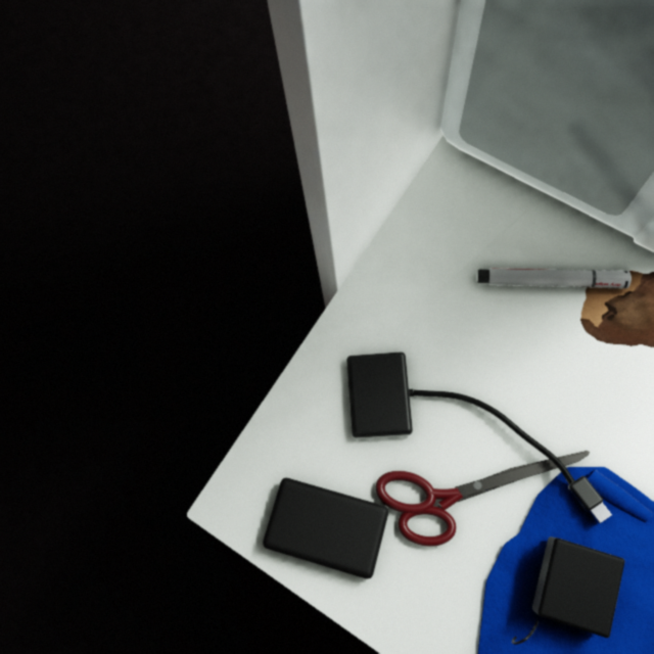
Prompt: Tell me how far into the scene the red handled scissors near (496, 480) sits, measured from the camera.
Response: That's 57.7 centimetres.

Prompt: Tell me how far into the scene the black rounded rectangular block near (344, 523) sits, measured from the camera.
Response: That's 56.1 centimetres.

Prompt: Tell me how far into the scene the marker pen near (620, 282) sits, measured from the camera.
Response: That's 61.5 centimetres.

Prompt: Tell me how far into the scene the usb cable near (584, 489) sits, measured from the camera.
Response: That's 55.2 centimetres.

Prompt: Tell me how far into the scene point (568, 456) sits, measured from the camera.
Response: That's 58.0 centimetres.

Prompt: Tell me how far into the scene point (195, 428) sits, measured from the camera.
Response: That's 137.6 centimetres.

